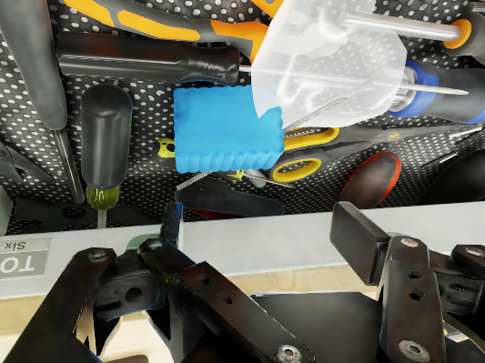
**Looking down from my wrist, is the black fluted screwdriver near x=145, y=55 off to my left? True or false?**
True

**Looking down from my wrist, is the clear plastic bag near x=317, y=67 off to my left? True or false?**
False

**Looking down from my wrist, is the black orange screwdriver near x=475, y=27 off to my left? True or false?**
False

**Looking down from my wrist, is point x=434, y=1 off to my left? True or false?**
False

**How far is the black orange screwdriver near x=475, y=27 beyond where the jaws currently end, along the gripper axis? Use metres. Round it. Reply in plain English.**
The black orange screwdriver near x=475, y=27 is 0.03 m ahead.

**how far is the hand from the blue block near x=234, y=127 at the finger tips
Use metres. Round it. Reply in plain English.**
The blue block near x=234, y=127 is 0.05 m away.

**Tell me how much farther the gripper must advance to line up with the clear plastic bag near x=317, y=67. Use metres. Round it. Reply in plain English.**
Something like 0.03 m.

**In the robot's wrist image, does the tool tip move up or down to aim at the black orange screwdriver near x=475, y=27? Reply in plain English.**
Up, in the camera frame.

